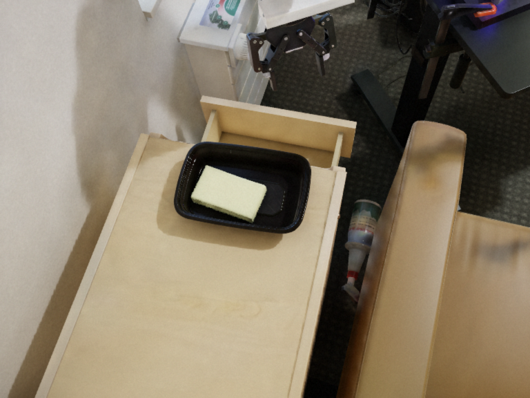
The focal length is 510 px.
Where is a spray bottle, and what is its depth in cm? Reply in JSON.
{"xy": [366, 218], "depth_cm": 155.7}
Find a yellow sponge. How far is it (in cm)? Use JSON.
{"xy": [231, 200], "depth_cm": 86.5}
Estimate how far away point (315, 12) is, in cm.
71.4
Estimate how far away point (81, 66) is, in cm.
87.6
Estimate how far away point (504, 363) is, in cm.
102.7
